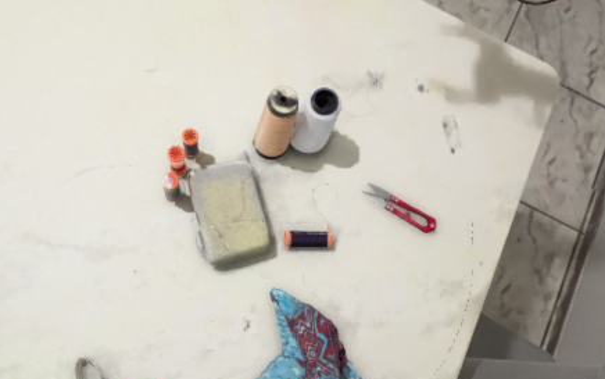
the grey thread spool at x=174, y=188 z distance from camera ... 62 centimeters
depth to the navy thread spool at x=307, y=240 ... 67 centimeters
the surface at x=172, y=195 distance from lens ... 64 centimeters
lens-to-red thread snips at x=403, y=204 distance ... 71 centimeters
